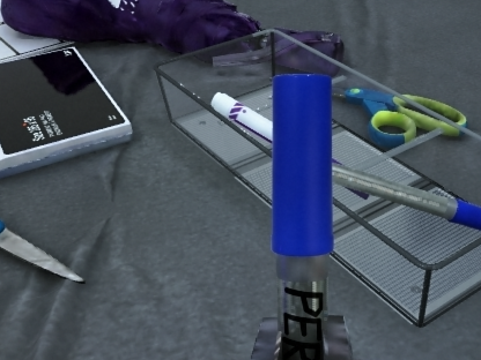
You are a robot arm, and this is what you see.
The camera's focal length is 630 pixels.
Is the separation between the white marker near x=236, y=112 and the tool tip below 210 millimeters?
no
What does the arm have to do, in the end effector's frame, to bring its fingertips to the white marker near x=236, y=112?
54 millimeters to the left, 64 millimeters up, 311 millimeters forward
